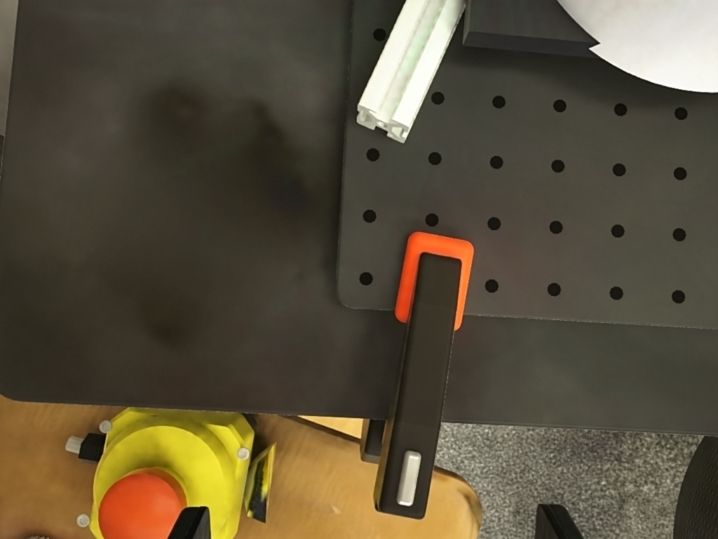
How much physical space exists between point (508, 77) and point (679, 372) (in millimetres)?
142

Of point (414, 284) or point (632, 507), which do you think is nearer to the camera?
point (414, 284)

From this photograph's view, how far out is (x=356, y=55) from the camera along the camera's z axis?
0.231 m

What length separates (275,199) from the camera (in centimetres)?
23.6

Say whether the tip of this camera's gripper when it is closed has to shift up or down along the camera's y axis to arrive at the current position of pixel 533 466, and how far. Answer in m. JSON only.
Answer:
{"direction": "down", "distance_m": 0.289}

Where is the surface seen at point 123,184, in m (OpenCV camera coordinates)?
(-0.099, -0.036, 0.235)

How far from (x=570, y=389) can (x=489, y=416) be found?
3.6cm

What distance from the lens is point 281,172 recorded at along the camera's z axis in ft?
0.777

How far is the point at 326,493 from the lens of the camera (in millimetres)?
328

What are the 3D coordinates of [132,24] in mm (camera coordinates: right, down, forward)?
(-97, -105, 240)

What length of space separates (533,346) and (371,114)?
115 mm

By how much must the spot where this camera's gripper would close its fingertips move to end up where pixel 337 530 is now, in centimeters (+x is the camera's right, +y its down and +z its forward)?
(-1.6, 8.7, 17.5)

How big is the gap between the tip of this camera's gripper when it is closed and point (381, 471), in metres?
0.054

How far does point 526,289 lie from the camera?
22.5 cm

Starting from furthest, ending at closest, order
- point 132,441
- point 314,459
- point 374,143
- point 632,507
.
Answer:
1. point 632,507
2. point 314,459
3. point 132,441
4. point 374,143

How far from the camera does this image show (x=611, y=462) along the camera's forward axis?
1013mm

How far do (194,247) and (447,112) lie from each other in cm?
11.9

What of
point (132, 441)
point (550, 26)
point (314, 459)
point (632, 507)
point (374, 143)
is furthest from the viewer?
point (632, 507)

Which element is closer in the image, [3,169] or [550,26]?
[550,26]

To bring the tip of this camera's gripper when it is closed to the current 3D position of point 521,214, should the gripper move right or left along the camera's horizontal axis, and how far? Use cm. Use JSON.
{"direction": "right", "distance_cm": 6.2}

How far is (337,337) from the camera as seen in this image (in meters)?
0.232

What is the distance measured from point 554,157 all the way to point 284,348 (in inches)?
5.34

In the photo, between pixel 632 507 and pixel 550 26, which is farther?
pixel 632 507

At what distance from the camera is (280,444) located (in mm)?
330

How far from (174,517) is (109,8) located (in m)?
0.218

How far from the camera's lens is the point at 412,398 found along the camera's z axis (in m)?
0.196

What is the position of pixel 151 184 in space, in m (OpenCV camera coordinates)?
(-0.087, -0.035, 0.235)
